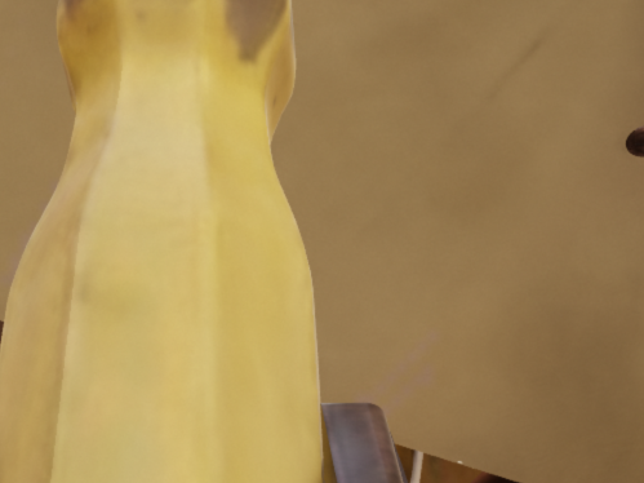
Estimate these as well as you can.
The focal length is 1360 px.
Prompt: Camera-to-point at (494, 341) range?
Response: 50.4cm

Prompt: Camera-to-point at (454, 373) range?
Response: 51.7cm

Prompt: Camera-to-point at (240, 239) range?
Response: 14.7cm

